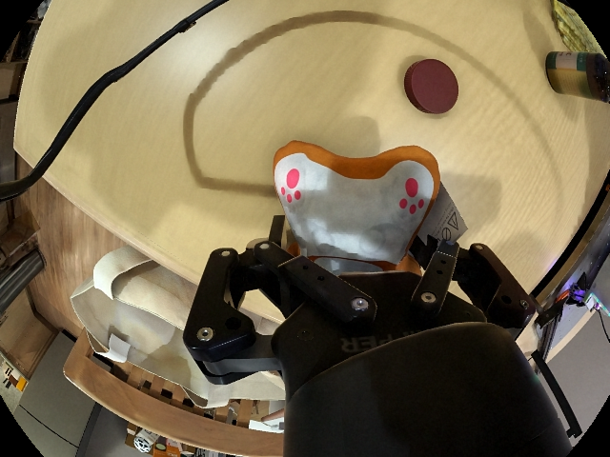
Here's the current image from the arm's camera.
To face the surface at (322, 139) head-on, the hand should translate 1.7 cm to the left and 5.6 cm up.
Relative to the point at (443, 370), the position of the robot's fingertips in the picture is higher.
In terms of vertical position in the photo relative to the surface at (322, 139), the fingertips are further down.
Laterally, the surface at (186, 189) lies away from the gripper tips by 12.1 cm to the left.
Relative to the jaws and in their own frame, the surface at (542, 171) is 22.8 cm to the right, 5.4 cm up and 1.3 cm forward.
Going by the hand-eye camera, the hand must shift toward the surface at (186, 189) up.
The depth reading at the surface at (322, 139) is 15.5 cm.
